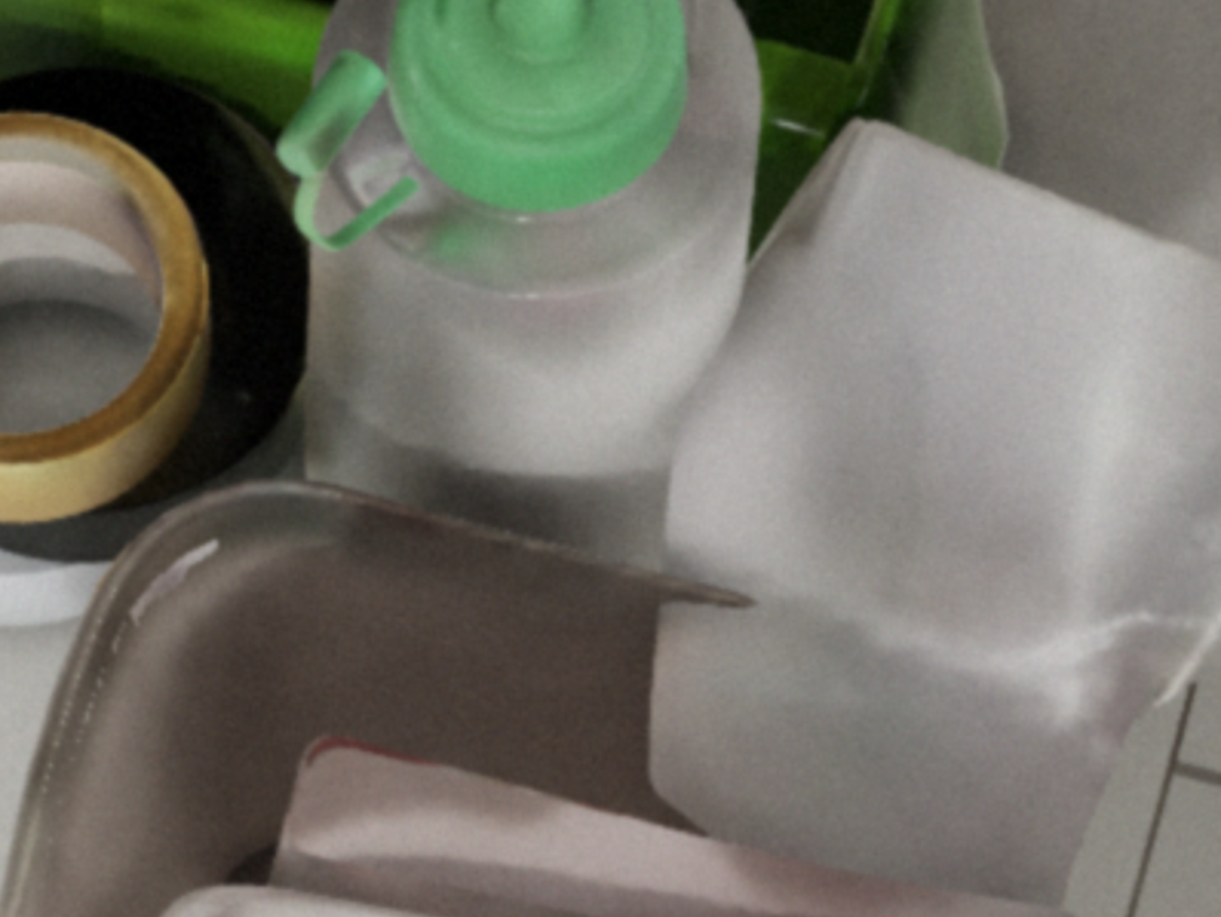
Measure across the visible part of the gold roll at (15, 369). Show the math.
Physical size ≈ 6.9 cm
Edge pixels: (15, 114), (15, 520)
Size in the image = 520 - 114 = 406 px
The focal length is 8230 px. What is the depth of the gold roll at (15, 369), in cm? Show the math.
Distance = focal length * physical size / size in the image = 8230 * 6.9 / 406 = 139.9 cm
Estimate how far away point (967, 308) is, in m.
1.310
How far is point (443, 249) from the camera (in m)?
1.263
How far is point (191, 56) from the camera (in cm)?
141.6
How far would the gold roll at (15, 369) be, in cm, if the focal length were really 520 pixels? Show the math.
Distance = focal length * physical size / size in the image = 520 * 6.9 / 406 = 8.8 cm
